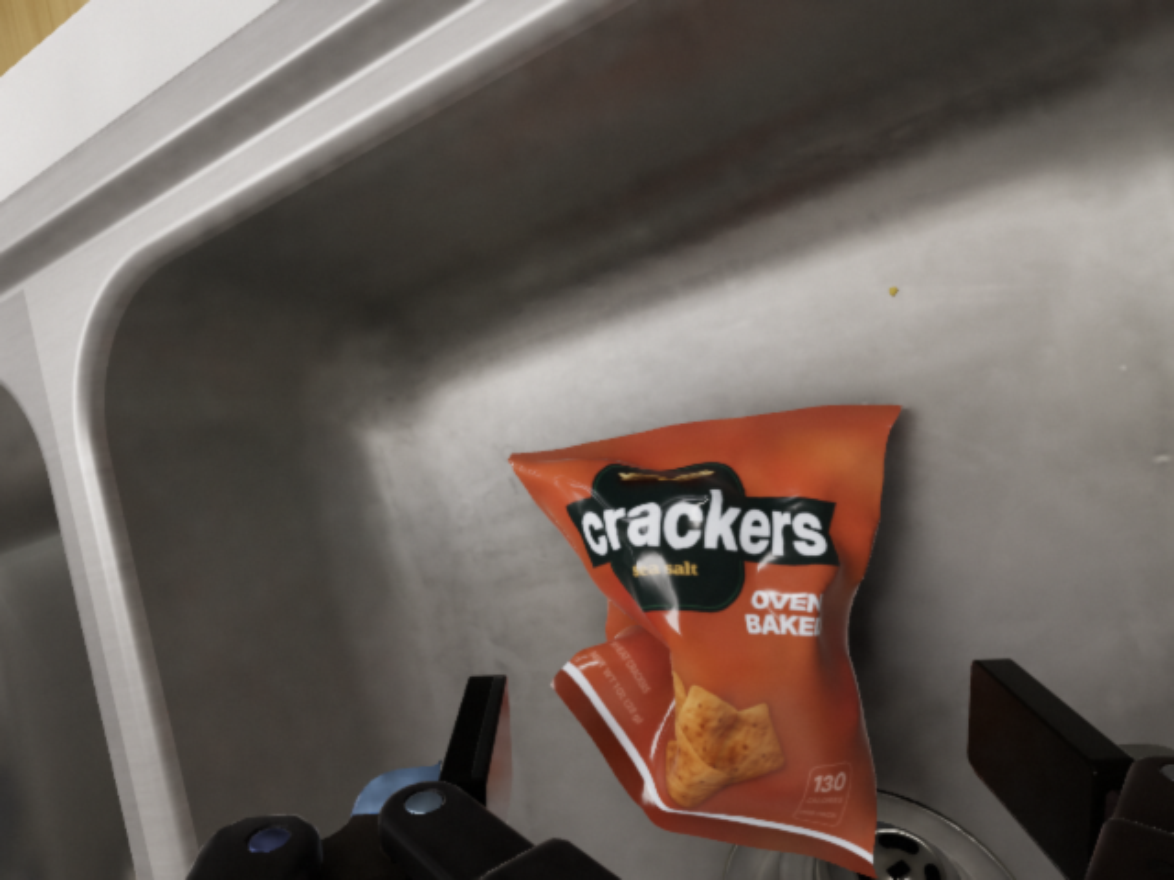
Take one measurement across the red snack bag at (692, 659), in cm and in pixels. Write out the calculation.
Physical size ≈ 13.5 cm
Edges: (683, 833), (705, 420)
Size in pixels = √((705 - 683)² + (833 - 420)²) = 414 px
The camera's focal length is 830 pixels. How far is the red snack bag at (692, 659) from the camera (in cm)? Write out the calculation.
Distance from the camera = focal length · physical size / size in pixels = 830 · 13.5 / 414 = 27.1 cm
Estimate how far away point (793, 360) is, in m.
0.290
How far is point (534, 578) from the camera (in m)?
0.347
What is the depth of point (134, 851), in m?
0.281
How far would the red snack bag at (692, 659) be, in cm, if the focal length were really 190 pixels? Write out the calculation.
Distance from the camera = focal length · physical size / size in pixels = 190 · 13.5 / 414 = 6.2 cm
